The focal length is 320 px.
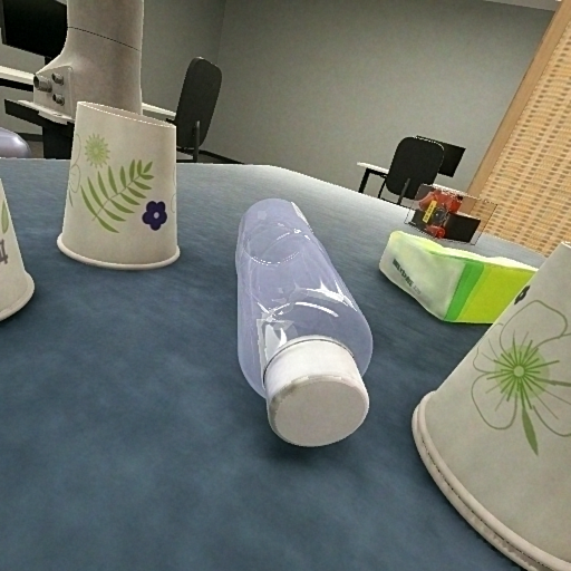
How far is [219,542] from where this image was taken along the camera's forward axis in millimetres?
86

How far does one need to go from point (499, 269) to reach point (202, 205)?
299mm

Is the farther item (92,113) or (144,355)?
(92,113)

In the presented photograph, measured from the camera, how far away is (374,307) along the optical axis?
0.246 meters

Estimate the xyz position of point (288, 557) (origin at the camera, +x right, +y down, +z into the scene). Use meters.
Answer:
(0.001, 0.073, 0.087)

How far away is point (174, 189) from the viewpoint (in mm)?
210

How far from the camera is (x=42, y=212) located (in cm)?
24.2

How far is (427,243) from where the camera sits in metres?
0.285

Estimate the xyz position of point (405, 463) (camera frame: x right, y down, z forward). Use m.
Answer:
(0.046, 0.069, 0.124)

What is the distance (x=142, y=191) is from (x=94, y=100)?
495 millimetres

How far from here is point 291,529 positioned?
0.306 feet

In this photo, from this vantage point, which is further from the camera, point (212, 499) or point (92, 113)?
point (92, 113)

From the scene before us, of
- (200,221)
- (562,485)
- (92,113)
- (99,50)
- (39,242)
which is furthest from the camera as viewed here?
(99,50)

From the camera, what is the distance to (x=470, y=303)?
0.251m

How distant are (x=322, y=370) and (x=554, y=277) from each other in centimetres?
7.8

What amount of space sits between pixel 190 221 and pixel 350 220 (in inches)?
11.59

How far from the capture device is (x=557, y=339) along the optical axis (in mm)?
94

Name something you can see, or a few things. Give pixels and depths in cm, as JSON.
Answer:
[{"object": "clear plastic box", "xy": [431, 216], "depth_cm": 58.0}, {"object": "translucent plastic bottle", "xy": [293, 265], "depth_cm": 13.3}, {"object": "paper cup", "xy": [142, 224], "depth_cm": 19.4}, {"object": "yellow green tissue pack", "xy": [461, 272], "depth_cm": 24.0}]
